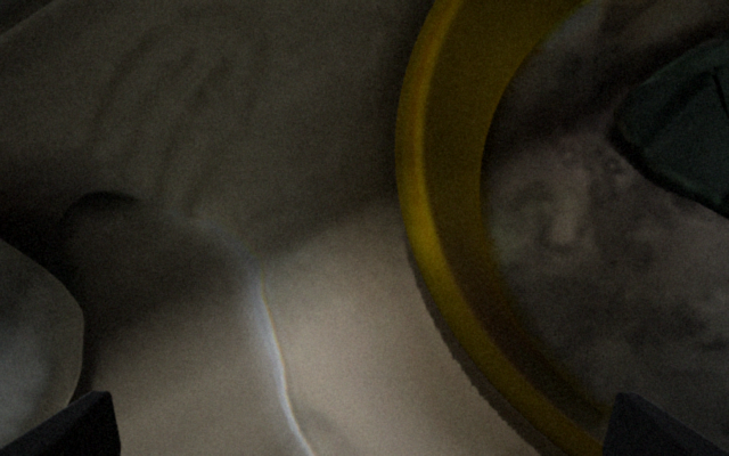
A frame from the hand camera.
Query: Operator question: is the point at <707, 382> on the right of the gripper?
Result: yes
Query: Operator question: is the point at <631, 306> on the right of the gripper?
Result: yes
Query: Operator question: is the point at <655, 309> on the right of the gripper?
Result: yes
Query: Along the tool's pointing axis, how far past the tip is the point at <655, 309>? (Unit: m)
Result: 0.158 m
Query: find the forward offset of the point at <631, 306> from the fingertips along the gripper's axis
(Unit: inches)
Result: 6.4 in
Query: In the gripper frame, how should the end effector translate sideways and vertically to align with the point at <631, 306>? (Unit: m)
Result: 0.116 m right and 0.089 m down
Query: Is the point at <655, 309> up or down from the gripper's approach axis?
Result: down
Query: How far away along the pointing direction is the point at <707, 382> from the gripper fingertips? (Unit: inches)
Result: 5.1 in
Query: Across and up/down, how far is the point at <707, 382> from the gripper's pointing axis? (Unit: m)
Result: 0.139 m right and 0.105 m down
